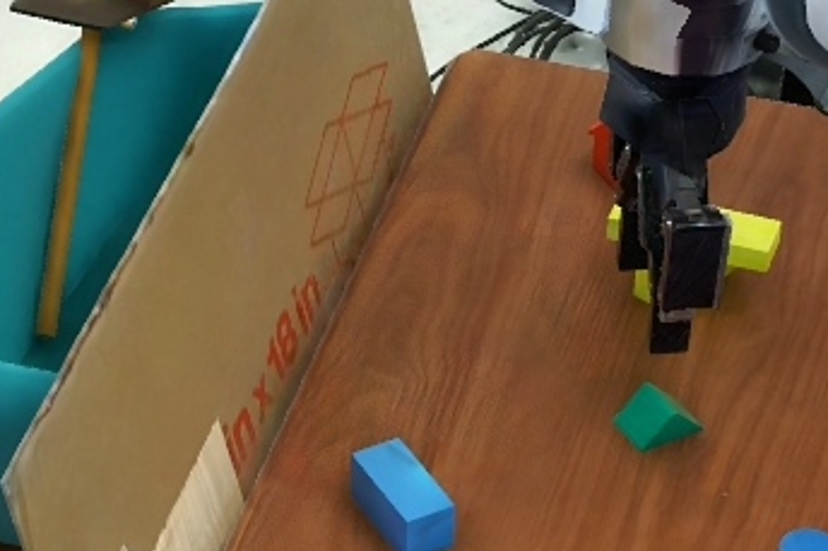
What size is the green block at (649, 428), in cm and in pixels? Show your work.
Physical span ≈ 3.4 cm
Edges: (634, 444), (677, 401)
Span in the image = sqrt((677 - 634)^2 + (444 - 401)^2) = 61 px
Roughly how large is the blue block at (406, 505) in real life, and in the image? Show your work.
Physical span ≈ 6.9 cm
Edges: (361, 450), (443, 550)
Span in the image = sqrt((443 - 361)^2 + (550 - 450)^2) = 129 px
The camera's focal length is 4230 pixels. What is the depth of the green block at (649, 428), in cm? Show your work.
Depth = focal length * physical span / span in the image = 4230 * 3.4 / 61 = 235.8 cm
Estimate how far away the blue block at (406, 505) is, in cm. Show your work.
Depth = focal length * physical span / span in the image = 4230 * 6.9 / 129 = 226.3 cm
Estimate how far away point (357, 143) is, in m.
2.399
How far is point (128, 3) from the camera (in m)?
2.514
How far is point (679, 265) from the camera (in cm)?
213.3
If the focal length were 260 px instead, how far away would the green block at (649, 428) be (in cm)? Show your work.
Depth = focal length * physical span / span in the image = 260 * 3.4 / 61 = 14.5 cm
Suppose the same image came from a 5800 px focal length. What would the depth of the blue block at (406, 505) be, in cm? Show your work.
Depth = focal length * physical span / span in the image = 5800 * 6.9 / 129 = 310.2 cm
